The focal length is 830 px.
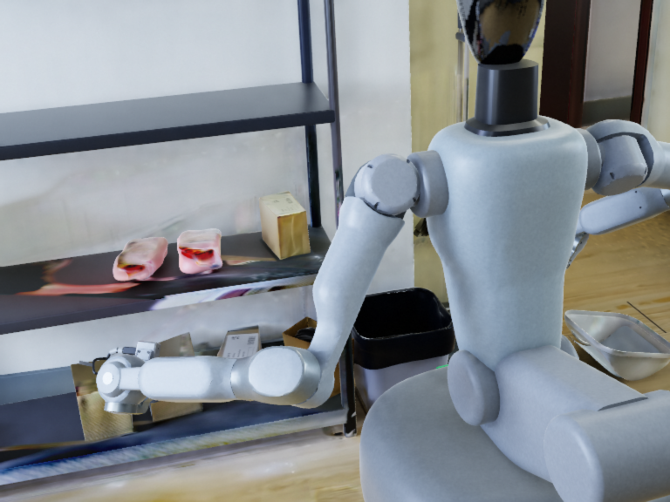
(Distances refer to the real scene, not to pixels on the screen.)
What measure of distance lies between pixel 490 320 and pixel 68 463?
1.021 meters

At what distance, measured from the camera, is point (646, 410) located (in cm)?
120.0

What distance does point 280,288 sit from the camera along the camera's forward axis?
181.3cm

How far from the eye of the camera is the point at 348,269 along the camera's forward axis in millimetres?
1347

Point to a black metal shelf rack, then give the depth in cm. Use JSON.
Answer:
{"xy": [156, 118], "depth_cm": 169.6}

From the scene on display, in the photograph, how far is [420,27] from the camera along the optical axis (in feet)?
6.958

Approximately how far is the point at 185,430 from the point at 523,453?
84.1 centimetres

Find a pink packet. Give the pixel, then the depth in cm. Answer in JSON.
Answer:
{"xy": [200, 254], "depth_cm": 181.6}

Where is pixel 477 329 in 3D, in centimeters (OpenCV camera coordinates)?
(25.0, 13.9, 146.4)

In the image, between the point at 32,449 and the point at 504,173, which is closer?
the point at 504,173

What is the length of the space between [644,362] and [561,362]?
2.853 ft

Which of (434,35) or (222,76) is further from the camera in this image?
(434,35)

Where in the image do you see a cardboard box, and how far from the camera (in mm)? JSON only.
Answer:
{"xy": [289, 235], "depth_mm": 1883}

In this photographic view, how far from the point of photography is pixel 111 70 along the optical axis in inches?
74.12

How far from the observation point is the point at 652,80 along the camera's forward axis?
3.233m

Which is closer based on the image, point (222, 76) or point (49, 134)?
point (49, 134)

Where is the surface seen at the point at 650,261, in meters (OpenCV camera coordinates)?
(1.063, 0.037, 2.812)

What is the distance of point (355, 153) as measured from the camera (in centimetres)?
206.5

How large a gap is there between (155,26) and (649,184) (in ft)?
3.612

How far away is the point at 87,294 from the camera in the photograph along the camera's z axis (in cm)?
178.5
